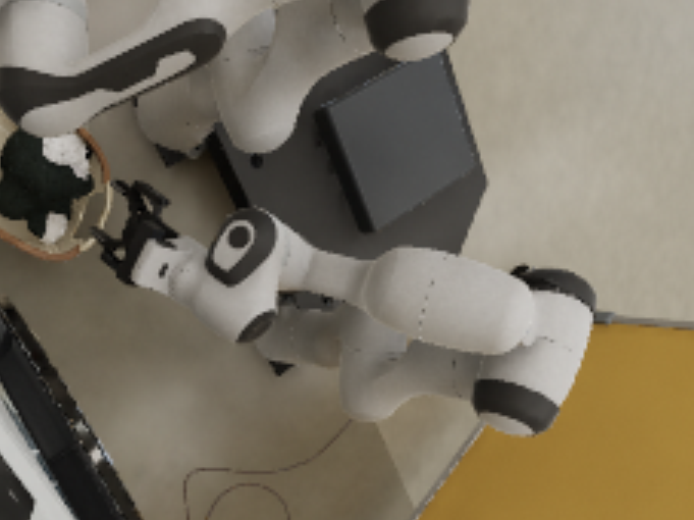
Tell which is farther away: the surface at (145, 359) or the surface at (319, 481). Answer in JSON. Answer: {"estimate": "surface at (319, 481)"}
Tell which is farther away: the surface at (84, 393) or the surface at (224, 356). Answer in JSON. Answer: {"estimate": "surface at (224, 356)"}
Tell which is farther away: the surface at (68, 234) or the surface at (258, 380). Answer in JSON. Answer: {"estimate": "surface at (258, 380)"}
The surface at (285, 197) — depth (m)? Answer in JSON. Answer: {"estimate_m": 1.22}
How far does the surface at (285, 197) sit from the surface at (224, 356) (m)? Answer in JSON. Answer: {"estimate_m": 0.36}
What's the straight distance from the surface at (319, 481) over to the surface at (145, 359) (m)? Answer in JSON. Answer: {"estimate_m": 0.54}
